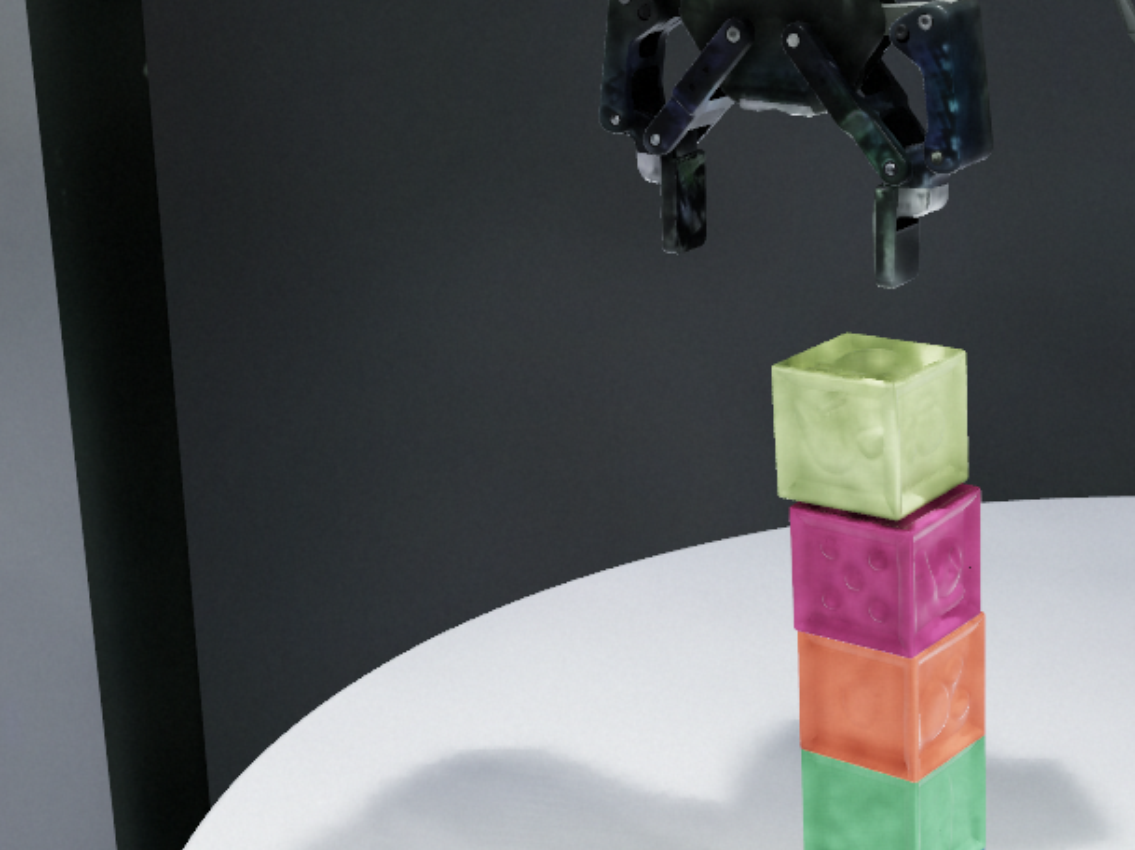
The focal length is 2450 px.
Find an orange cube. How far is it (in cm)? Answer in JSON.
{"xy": [861, 698], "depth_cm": 95.0}
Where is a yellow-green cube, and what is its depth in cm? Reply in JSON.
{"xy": [897, 425], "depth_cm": 90.3}
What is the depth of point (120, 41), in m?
2.131
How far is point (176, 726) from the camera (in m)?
2.302
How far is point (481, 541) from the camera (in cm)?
206.1
